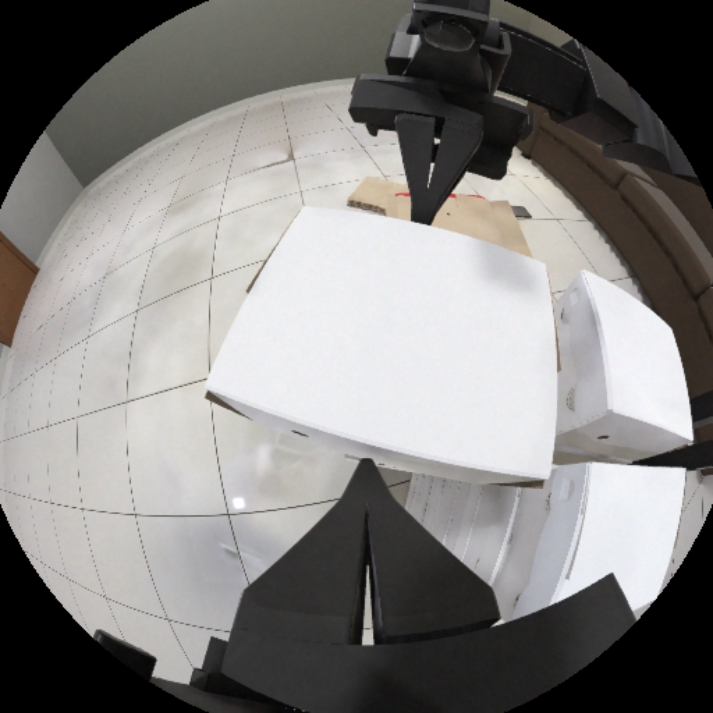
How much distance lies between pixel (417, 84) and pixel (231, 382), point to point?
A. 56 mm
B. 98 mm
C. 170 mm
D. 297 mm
C
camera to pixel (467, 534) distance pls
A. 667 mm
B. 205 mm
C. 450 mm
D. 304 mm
B
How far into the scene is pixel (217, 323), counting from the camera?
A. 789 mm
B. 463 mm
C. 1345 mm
A
